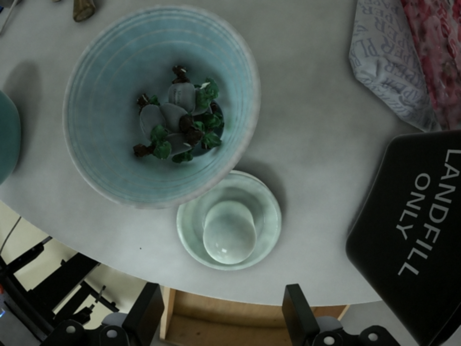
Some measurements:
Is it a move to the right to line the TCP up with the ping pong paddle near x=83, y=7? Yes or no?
no

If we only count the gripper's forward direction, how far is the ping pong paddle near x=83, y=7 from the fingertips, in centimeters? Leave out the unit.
6.8

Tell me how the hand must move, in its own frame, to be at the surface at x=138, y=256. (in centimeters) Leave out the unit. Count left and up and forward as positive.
[10.5, -4.1, 9.8]

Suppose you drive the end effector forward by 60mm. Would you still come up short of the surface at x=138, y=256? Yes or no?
yes

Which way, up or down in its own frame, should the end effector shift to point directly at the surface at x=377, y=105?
up

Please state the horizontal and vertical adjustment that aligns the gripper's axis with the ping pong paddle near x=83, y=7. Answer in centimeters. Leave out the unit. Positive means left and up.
[18.1, 27.3]

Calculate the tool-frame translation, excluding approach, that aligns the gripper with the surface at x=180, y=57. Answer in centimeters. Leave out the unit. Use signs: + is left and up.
[2.9, 14.3]

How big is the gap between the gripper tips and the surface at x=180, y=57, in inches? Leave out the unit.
5.9

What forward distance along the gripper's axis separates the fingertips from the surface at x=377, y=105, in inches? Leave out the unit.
4.0

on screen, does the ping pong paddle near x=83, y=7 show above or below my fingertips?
above

